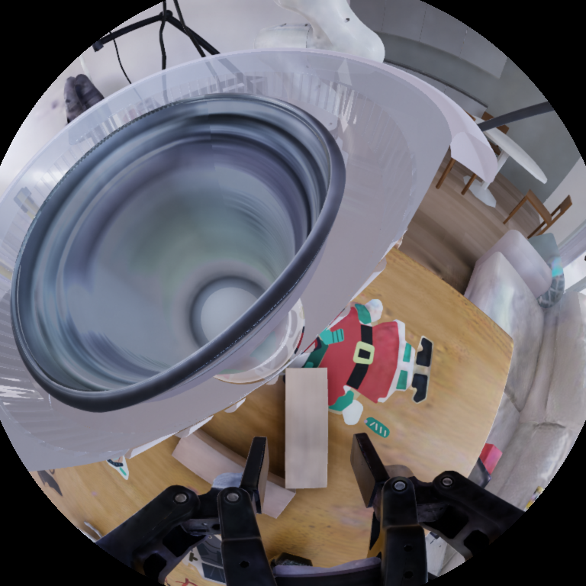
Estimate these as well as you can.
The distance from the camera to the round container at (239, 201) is 9.2 centimeters.
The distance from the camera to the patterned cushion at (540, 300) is 77.4 centimeters.
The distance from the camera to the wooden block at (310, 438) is 10.5 centimeters.
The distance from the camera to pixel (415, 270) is 16.5 centimeters.
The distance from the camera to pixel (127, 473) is 9.4 centimeters.
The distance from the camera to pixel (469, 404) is 11.9 centimeters.
